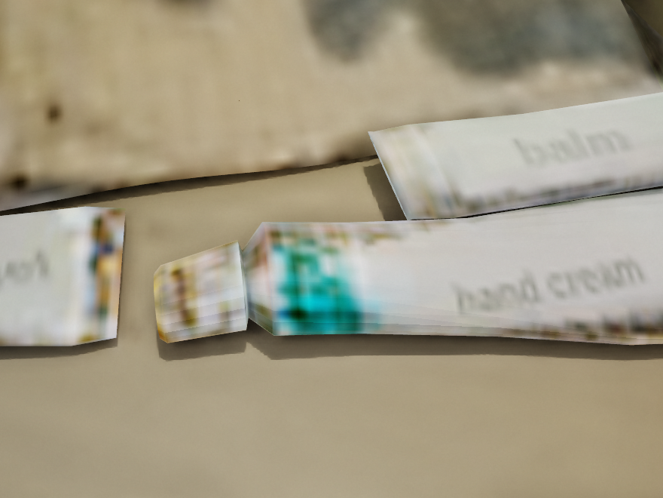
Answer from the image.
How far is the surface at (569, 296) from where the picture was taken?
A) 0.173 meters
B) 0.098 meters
A) 0.173 meters
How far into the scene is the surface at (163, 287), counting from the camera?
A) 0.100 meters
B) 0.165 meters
B) 0.165 meters
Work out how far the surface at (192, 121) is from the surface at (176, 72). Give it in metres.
0.012 meters.
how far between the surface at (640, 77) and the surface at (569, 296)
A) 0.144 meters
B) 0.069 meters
B) 0.069 meters
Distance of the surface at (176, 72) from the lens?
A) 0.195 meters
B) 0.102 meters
A) 0.195 meters
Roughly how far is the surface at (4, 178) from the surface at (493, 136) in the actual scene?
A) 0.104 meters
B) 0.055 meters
A) 0.104 meters
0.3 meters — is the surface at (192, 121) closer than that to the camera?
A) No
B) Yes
B) Yes
